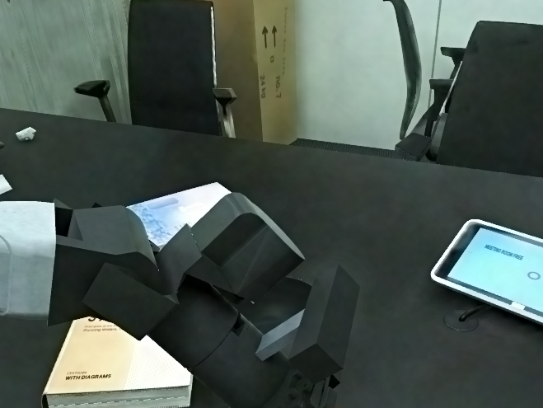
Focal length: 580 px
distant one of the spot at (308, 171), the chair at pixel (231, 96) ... chair at pixel (231, 96)
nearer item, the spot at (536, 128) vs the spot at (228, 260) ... spot at (228, 260)
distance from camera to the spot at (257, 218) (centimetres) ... 39
